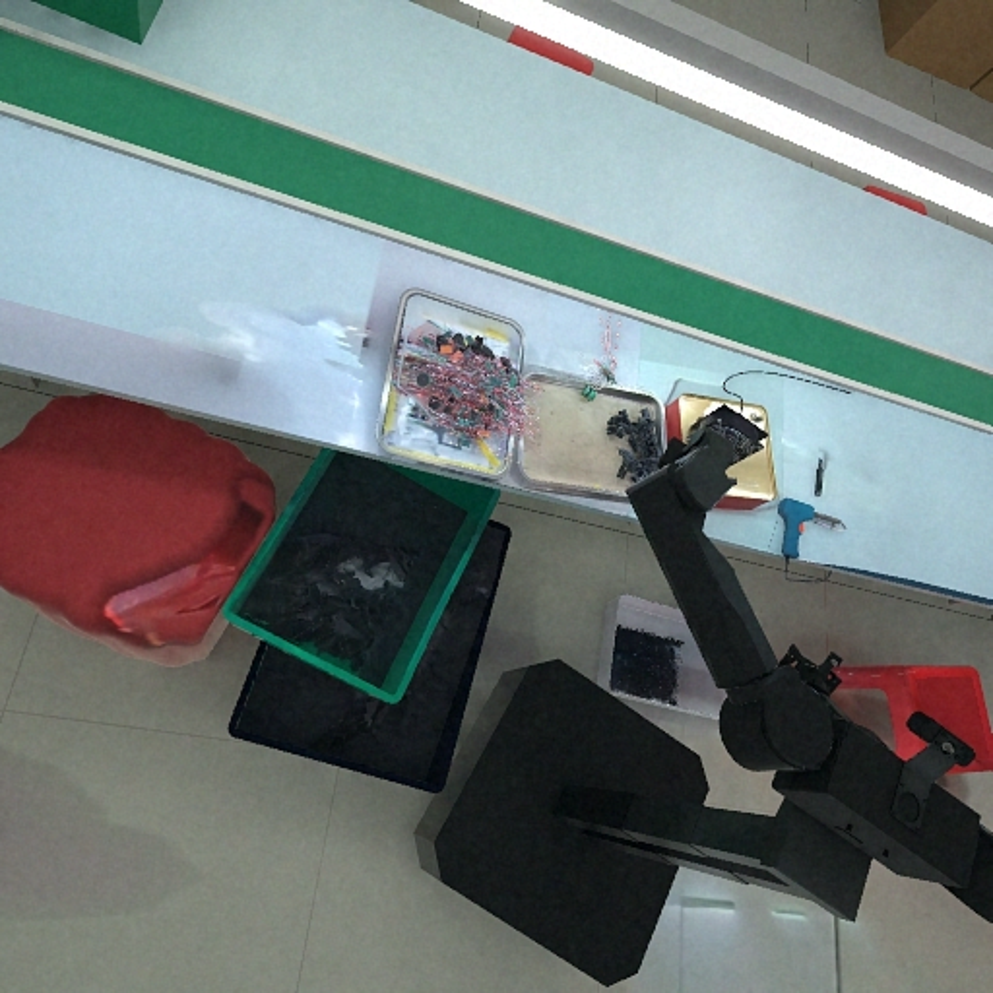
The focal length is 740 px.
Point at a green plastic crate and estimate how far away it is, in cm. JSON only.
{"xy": [402, 534], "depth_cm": 185.7}
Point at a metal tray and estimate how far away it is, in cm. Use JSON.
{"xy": [509, 344], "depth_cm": 159.9}
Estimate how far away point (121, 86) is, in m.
1.481
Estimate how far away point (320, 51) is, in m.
1.677
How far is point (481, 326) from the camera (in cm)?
158.7
